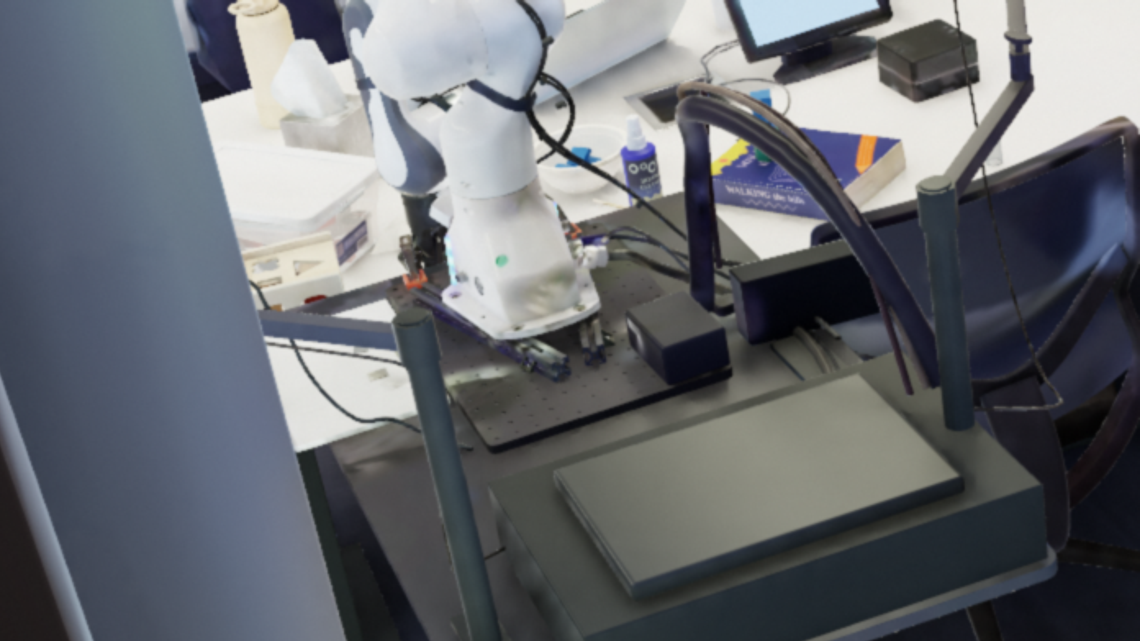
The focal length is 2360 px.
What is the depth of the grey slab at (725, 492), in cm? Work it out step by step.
Real span ≈ 35.1 cm
Opposite edges: (591, 537), (915, 429)
Apparent span = √((915 − 591)² + (537 − 429)²) = 342 px
Distance = focal length × real span / apparent span = 2360 × 35.1 / 342 = 242.2 cm
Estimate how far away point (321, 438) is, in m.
2.775
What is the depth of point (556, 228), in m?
2.863
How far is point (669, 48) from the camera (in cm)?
399.8
